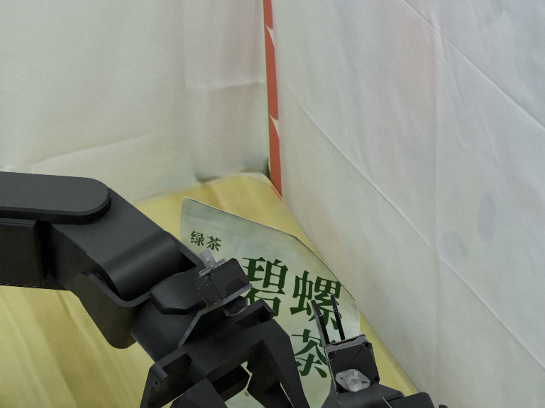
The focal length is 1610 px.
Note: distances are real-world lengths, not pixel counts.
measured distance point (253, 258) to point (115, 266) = 19 centimetres
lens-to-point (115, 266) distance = 113 centimetres
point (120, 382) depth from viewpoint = 142 centimetres
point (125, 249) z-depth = 114 centimetres
